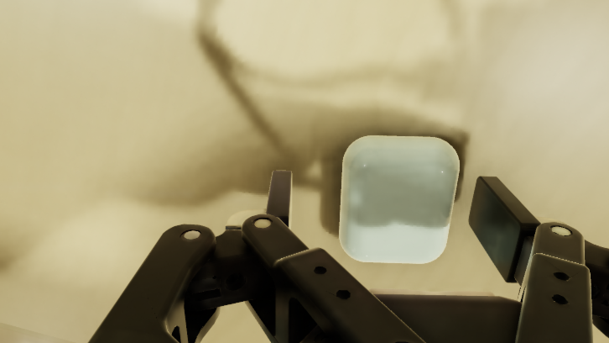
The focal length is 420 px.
More than 0.1 m between the camera and the point at x=160, y=182? Return a boolean.
Answer:
True
Camera-wise, the white rounded case @ x=391, y=180 or the point at x=7, y=150, which is closer? Answer in a sentence.
Answer:
In this photo, of the white rounded case @ x=391, y=180 and the point at x=7, y=150, the one closer to the camera is the white rounded case @ x=391, y=180.
The point at x=341, y=268 is how far from the camera? Tell me briefly.
Answer:
The point at x=341, y=268 sits 0.093 m from the camera.
The point at x=7, y=150 to the point at x=39, y=232, how far? Answer in a sentence.
Answer:
The direct distance between the point at x=7, y=150 and the point at x=39, y=232 works out to 0.040 m.
depth from camera for the point at x=471, y=225
Answer in a sentence.
Answer:
The estimated depth of the point at x=471, y=225 from the camera is 0.163 m.
